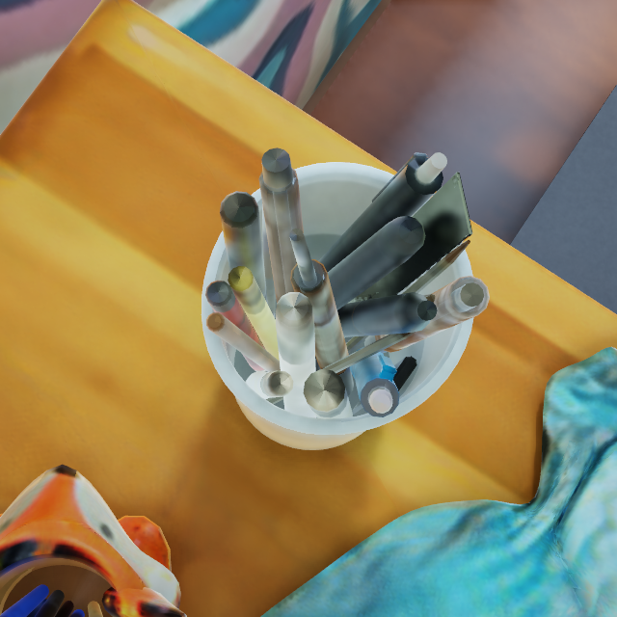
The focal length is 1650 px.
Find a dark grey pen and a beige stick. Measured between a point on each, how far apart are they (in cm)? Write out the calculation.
Dark grey pen: at (356, 266), depth ≈ 42.4 cm
Beige stick: at (270, 363), depth ≈ 47.8 cm
Gap across the image ≈ 3.5 cm
Depth gap = 47.8 - 42.4 = 5.4 cm
Straight-line distance = √(gap across the image² + depth gap²) = √(3.5² + 5.4²) = 6.4 cm
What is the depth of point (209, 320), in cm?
39.2
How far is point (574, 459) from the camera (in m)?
0.513
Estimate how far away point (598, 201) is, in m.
1.252
